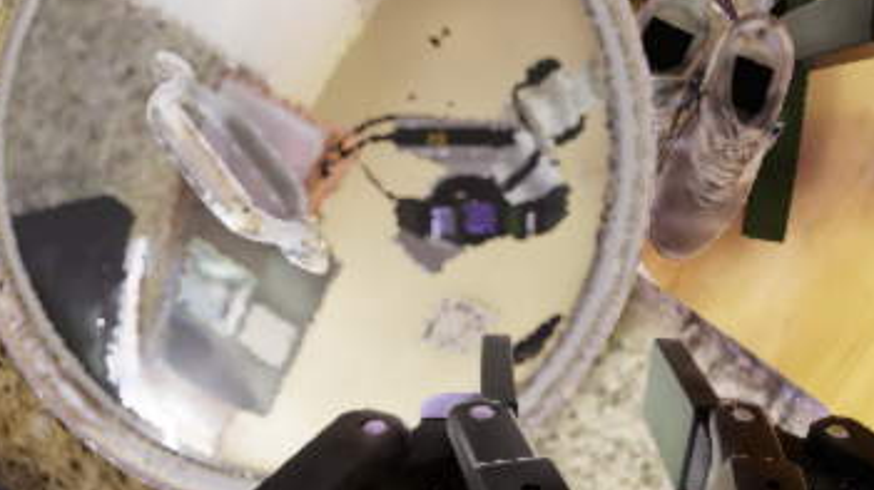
[request] How far ahead of the fingertips is the pot lid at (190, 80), measured along the gripper's pointing direction? [millimeters] Reply in plain English.
[reply] 106 mm from the fingertips.
[request] From the tips of the fingers, how far forward along the approach axis is the surface at (26, 329)? [millimeters] Reply in plain English.
[reply] About 119 mm along the axis.
[request] how far to strafe and how far to raise or lower to aim at the pot lid
[millimeters] Reply in plain English.
[reply] Jog 133 mm to the left and 68 mm up.
[request] left or right to line up w/ the surface at (26, 329)? Reply in plain English.
[reply] My answer: left.
